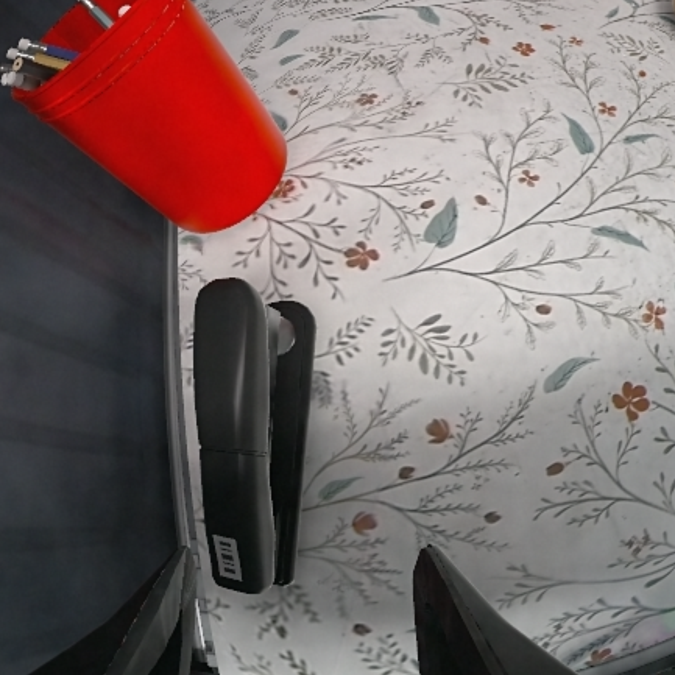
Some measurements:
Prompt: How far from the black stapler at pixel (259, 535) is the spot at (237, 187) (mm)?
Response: 194mm

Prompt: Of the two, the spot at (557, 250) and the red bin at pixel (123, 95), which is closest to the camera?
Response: the red bin at pixel (123, 95)

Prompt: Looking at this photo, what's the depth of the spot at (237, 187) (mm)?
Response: 247mm

